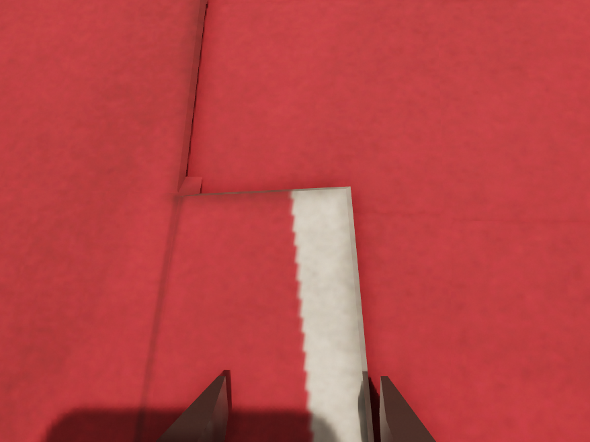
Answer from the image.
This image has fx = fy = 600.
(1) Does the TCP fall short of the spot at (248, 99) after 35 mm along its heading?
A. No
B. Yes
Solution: B. Yes
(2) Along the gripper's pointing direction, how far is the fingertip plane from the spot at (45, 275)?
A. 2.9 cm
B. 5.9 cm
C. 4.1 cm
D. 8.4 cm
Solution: C. 4.1 cm
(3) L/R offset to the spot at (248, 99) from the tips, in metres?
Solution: left by 0.020 m
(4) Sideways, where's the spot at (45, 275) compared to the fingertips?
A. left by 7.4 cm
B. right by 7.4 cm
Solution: A. left by 7.4 cm
